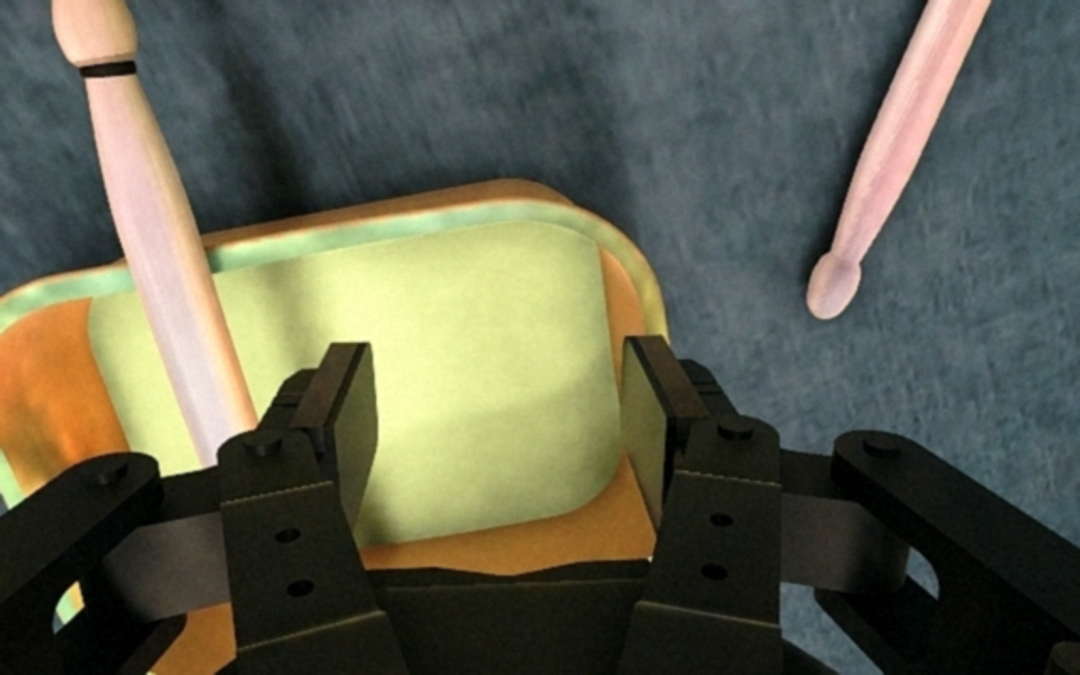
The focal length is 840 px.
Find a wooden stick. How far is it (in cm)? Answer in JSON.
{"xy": [878, 186], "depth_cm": 23.3}
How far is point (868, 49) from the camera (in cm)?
23.2
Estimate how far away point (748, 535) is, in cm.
8.4
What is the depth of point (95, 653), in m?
0.10
